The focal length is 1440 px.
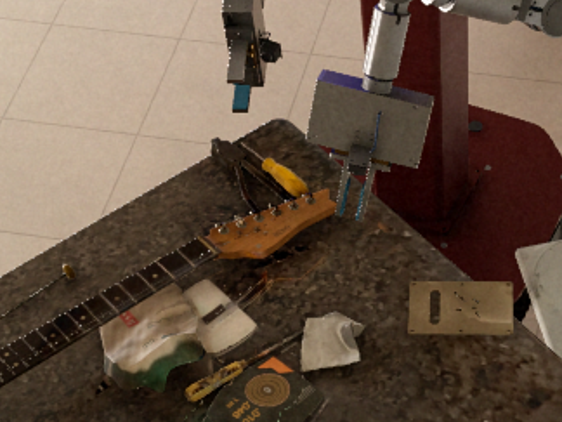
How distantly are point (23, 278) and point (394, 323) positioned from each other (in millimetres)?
518

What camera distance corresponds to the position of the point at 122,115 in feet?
10.962

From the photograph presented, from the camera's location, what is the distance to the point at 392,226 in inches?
79.53

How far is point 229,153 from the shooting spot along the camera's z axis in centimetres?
213.1

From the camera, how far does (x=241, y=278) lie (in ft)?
6.511

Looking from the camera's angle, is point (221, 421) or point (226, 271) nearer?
point (221, 421)

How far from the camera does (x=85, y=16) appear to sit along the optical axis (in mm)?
3585

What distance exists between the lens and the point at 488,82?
330.0cm

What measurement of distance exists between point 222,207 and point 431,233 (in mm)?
628

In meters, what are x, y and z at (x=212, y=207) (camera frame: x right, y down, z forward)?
(-0.097, -0.004, 2.079)

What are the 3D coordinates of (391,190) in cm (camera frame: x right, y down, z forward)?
(19.7, -3.8, 259.1)

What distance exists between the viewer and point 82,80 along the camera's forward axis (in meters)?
3.432

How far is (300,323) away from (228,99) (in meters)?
1.484

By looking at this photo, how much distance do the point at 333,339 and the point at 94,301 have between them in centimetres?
31.1

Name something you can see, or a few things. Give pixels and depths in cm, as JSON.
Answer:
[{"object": "beige cover plate", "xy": [500, 308], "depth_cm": 190.0}]

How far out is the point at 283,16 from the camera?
351.9 centimetres
